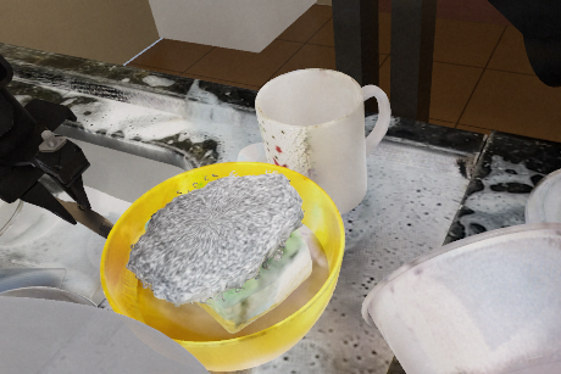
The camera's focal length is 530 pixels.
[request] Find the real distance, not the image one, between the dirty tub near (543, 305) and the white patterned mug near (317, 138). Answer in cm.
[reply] approx. 19.3cm
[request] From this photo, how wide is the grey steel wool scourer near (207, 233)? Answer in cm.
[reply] approx. 9.7cm
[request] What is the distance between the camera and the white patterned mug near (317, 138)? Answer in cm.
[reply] approx. 36.5cm
